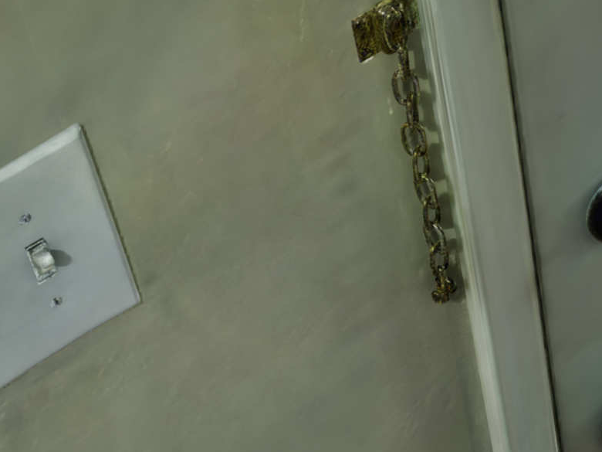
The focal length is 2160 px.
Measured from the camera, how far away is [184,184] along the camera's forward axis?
104.6 cm

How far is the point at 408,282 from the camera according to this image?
47.00 inches

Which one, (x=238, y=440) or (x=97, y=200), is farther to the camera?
(x=238, y=440)

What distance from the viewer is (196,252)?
1.079 metres

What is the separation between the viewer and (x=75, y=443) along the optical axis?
110.7cm

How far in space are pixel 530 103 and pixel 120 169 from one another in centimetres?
26.2

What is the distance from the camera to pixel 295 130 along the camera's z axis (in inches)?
42.17

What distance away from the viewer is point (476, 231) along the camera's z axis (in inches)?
46.20

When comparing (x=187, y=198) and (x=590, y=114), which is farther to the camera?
(x=590, y=114)

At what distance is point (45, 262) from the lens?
99.9 cm

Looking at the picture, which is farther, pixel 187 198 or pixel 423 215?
pixel 423 215

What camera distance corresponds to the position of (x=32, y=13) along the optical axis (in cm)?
93.1

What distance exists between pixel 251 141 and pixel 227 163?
0.62 inches

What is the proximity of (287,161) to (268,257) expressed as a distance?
60 mm

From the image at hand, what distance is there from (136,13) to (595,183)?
37.5 cm

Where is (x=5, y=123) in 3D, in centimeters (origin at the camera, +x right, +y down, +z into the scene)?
(-13.1, -4.6, 95.7)

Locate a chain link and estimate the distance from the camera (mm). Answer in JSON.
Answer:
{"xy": [441, 298], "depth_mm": 1189}

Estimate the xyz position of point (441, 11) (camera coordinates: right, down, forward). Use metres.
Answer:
(0.069, -0.105, 1.056)
